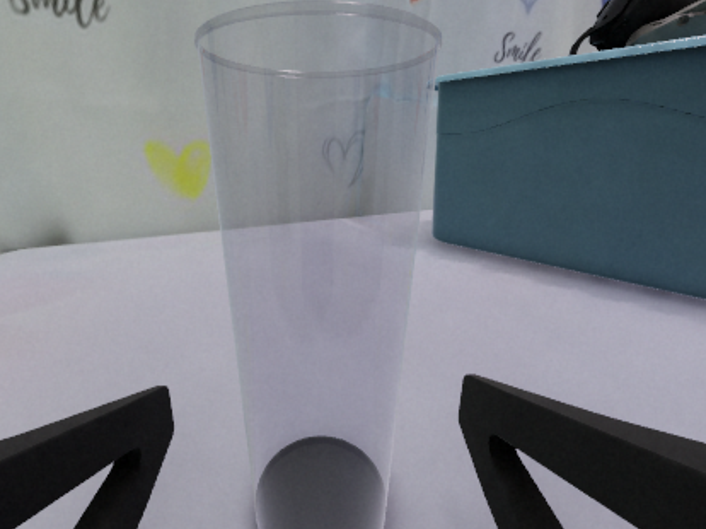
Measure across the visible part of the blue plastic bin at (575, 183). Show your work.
True size ≈ 19.4 cm
Edge pixels: (637, 44), (675, 293)
Apparent size = sqrt((675 - 637)^2 + (293 - 44)^2) = 252 px
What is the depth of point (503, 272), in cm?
31.8
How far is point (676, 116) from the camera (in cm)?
23.6
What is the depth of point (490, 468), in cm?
6.8
